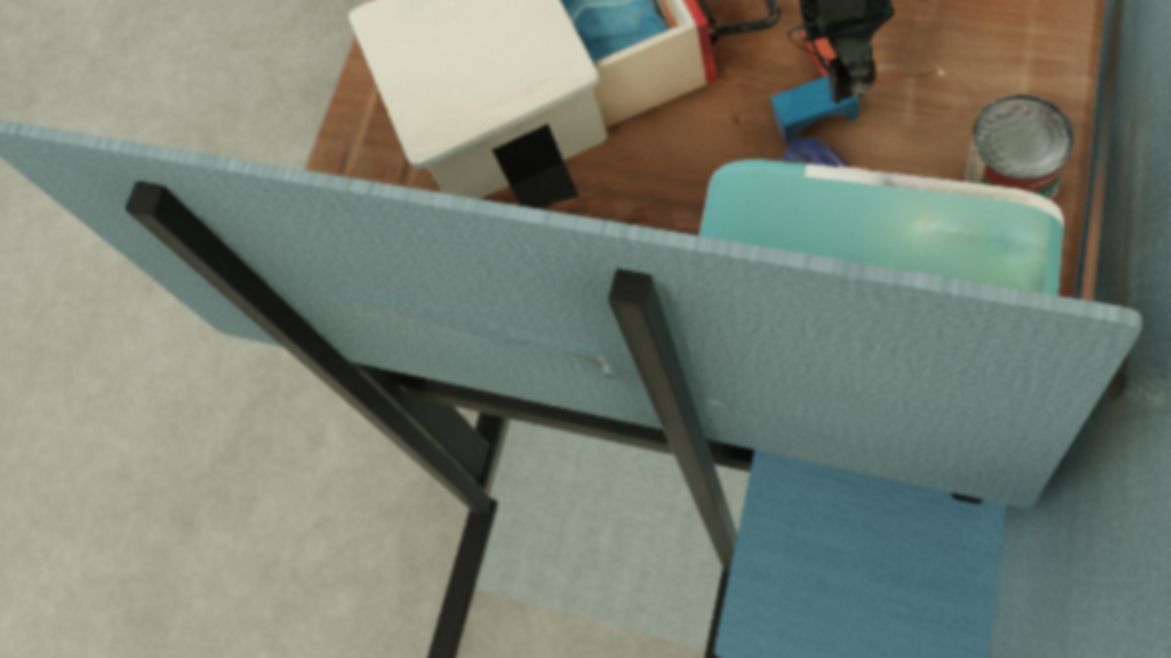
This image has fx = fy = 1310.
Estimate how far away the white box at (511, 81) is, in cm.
94.9
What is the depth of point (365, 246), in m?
0.814
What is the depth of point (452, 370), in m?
1.048
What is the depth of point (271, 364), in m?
1.746
